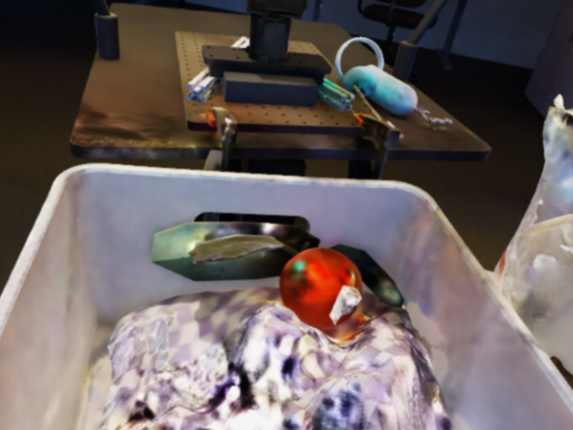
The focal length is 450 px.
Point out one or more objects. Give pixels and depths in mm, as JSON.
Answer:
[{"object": "pale blue rounded cylinder", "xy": [392, 95], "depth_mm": 743}]

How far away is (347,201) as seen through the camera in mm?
395

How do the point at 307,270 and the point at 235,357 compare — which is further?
the point at 307,270

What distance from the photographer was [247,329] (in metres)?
0.34

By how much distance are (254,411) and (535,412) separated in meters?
0.17

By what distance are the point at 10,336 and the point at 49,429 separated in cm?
10.3

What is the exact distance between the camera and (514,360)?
27.4cm

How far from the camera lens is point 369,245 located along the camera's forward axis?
16.86 inches

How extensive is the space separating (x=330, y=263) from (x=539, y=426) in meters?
0.17

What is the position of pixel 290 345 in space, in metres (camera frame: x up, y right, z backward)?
(-0.095, 0.003, -0.330)

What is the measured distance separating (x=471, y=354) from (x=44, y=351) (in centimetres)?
27.9

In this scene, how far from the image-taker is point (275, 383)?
1.018ft

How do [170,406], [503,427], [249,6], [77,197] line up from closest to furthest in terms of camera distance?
1. [503,427]
2. [170,406]
3. [77,197]
4. [249,6]

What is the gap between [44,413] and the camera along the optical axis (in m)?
0.28

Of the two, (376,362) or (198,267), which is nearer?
(376,362)

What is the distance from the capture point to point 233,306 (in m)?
0.39

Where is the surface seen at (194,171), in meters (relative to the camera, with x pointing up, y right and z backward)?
(0.034, -0.073, -0.357)

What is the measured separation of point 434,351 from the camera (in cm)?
35.2
